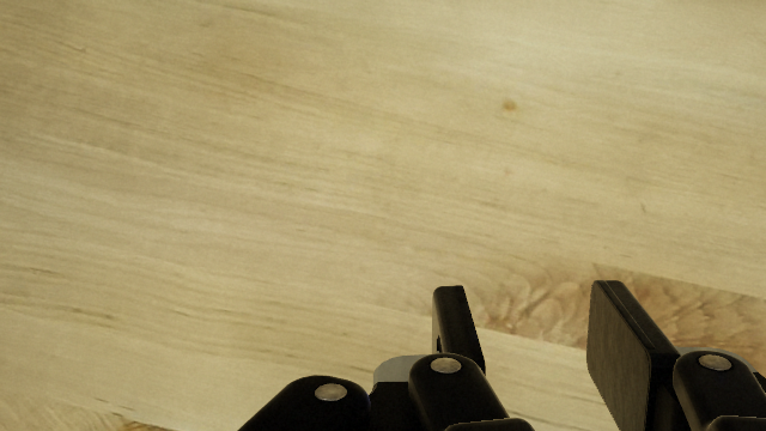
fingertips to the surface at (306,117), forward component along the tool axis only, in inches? Roughly 8.6 inches
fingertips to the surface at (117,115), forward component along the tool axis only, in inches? Roughly 9.0 inches
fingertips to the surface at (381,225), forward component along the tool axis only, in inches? Roughly 8.0 inches
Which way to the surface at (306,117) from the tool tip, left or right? Left
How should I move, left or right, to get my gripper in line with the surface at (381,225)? Left
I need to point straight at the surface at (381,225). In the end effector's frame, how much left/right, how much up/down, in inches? 1.1 inches to the left, then 1.8 inches down
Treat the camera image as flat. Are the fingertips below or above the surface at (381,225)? Below
